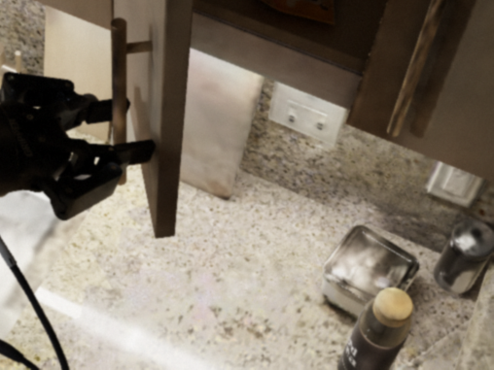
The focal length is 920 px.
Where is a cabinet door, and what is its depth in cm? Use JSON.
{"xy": [142, 30], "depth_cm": 75.3}
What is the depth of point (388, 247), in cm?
146.4
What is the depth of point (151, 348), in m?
1.421
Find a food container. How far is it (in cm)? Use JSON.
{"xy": [365, 260], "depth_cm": 144.9}
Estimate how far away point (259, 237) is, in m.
1.550
